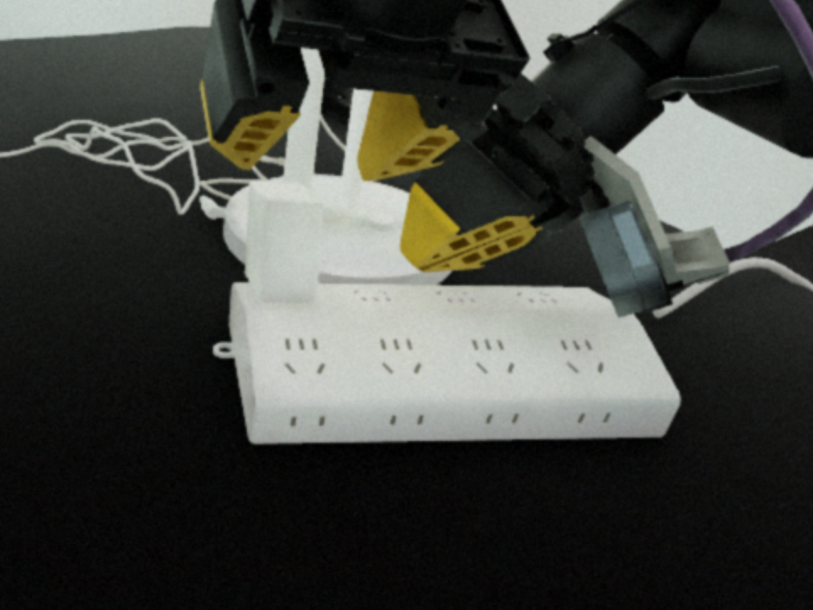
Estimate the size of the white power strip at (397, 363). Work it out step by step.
Actual size ~ 20.5 cm
Edge pixels: (235, 363), (662, 363)
Size in pixels = 662 - 235 = 427 px
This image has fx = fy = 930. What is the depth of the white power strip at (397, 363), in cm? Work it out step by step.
Depth = focal length * actual size / size in pixels = 930 * 20.5 / 427 = 44.6 cm
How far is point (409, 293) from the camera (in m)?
0.49
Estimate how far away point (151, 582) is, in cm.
33.8
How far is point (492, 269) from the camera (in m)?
0.59
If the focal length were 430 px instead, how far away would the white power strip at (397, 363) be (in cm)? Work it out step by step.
Depth = focal length * actual size / size in pixels = 430 * 20.5 / 427 = 20.6 cm
